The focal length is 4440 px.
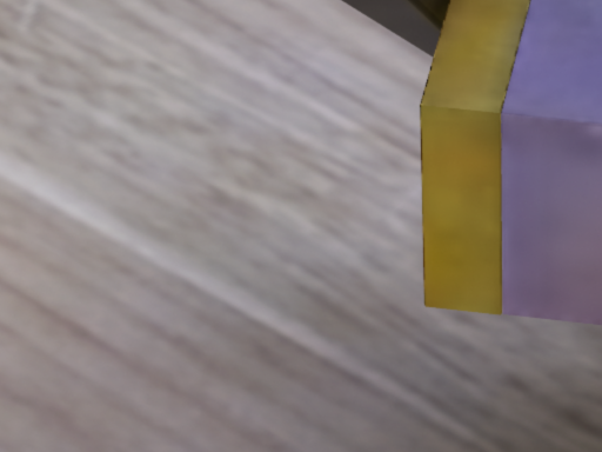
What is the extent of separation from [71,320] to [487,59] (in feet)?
0.28

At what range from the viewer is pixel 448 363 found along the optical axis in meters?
0.57

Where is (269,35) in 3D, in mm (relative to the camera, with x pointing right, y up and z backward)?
(-4, 27, -626)

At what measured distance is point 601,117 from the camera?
1.686 feet

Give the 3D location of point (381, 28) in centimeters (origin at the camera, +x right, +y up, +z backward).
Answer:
(1.1, 2.8, -62.6)

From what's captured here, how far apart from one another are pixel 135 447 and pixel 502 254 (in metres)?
0.06

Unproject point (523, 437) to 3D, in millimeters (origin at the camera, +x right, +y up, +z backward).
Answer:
(28, -27, -565)

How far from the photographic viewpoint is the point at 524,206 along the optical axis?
0.52 meters

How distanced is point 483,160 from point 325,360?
64 mm

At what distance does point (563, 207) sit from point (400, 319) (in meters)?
0.06

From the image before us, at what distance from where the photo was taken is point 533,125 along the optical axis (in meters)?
0.52

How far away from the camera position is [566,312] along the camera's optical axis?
534 millimetres

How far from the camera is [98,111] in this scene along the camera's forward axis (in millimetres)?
614

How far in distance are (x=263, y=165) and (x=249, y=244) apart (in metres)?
0.02

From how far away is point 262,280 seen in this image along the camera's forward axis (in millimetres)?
588

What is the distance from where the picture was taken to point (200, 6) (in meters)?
0.63

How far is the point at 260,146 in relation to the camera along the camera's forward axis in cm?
60.8
